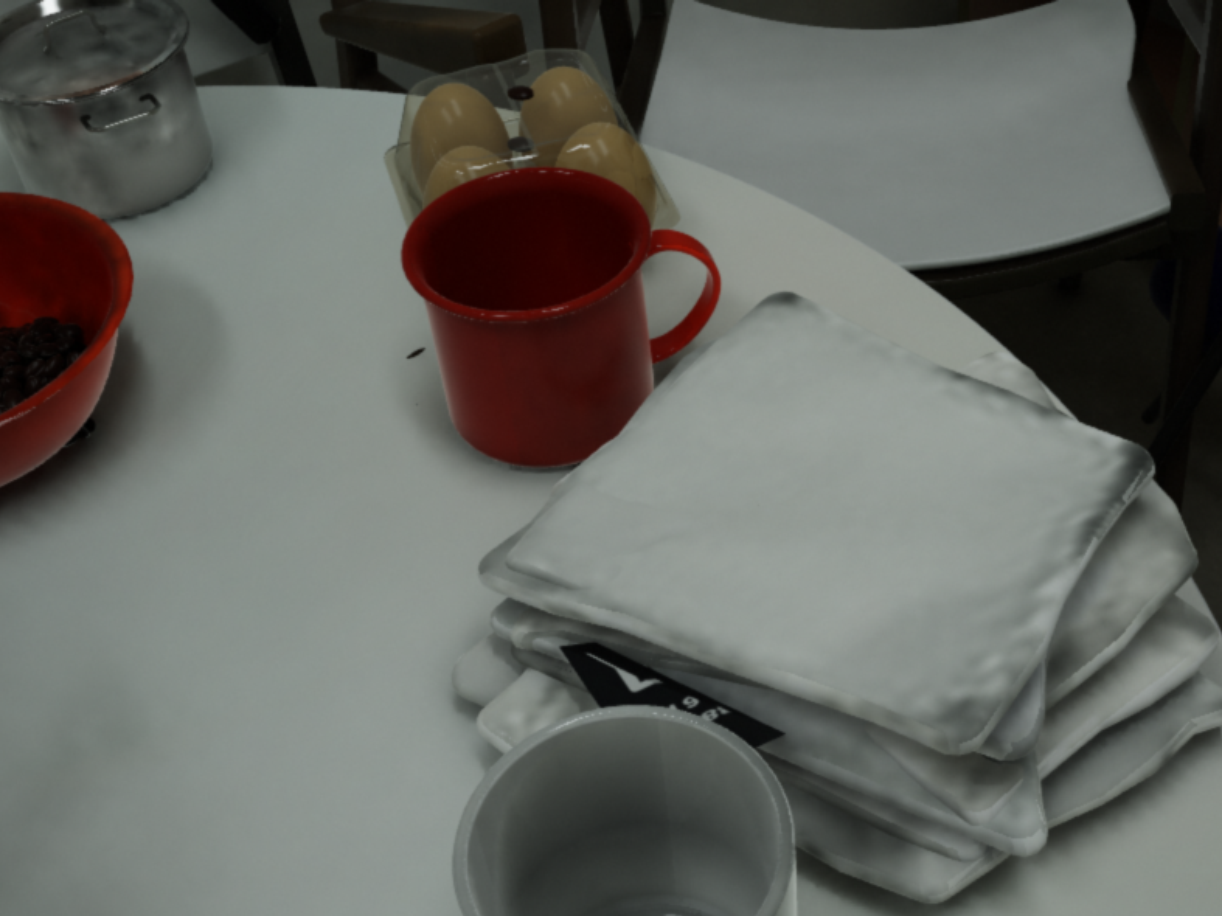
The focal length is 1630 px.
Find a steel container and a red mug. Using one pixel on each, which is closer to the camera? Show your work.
Steel container: pixel (160, 120), depth ≈ 73.1 cm
Red mug: pixel (541, 277), depth ≈ 65.1 cm
Comparison: 65.1 < 73.1
Closer to the camera: red mug
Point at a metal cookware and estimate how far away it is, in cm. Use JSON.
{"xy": [98, 34], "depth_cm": 73.3}
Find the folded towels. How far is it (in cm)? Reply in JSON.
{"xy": [828, 533], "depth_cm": 48.9}
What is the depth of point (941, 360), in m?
0.653
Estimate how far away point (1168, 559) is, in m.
0.493
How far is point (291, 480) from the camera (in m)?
0.623
